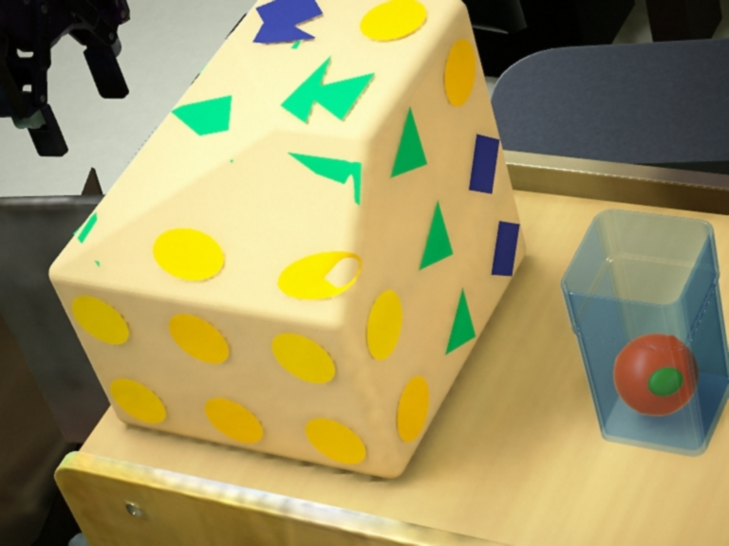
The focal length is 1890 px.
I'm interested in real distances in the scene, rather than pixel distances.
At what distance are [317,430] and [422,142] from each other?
0.507 ft

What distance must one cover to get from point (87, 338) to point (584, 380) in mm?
260

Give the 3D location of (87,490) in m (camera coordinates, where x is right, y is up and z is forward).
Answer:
(-0.148, -0.116, 1.009)

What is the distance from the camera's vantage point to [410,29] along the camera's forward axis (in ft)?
3.054

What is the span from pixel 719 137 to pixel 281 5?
3.365 ft

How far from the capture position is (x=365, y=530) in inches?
36.13

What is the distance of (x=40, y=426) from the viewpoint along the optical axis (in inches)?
68.89

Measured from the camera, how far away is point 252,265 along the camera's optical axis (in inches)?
35.66

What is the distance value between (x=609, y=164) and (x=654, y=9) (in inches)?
67.59

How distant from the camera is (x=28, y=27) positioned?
119.6cm

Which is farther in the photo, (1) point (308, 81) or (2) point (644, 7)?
(2) point (644, 7)

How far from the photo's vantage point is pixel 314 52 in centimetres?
93.9

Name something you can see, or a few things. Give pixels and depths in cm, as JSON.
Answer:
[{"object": "multicoloured big block", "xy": [299, 285], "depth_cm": 89.1}, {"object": "translucent blue container", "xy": [647, 388], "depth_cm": 90.1}]

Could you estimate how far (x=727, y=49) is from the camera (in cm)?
202.8

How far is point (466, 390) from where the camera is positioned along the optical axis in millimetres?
996

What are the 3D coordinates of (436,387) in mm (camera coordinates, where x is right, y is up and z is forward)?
(37, -59, 974)

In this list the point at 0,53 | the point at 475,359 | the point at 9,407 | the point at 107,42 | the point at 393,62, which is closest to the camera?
the point at 393,62

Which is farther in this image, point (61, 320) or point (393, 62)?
point (61, 320)
